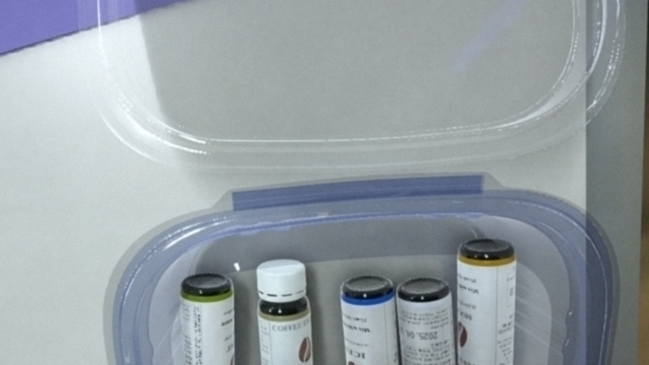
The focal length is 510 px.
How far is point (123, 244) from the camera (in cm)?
23.7
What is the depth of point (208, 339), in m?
0.222
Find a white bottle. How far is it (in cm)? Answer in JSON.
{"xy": [288, 350], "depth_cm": 22.5}
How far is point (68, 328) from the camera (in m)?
0.250
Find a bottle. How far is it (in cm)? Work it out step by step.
Location: (425, 335)
Edges: (402, 362), (455, 359)
Apparent span = √((455 - 402)² + (362 - 359)²) = 53 px
Physical span ≈ 2.3 cm
Distance = focal length × physical span / apparent span = 510 × 2.3 / 53 = 22.1 cm
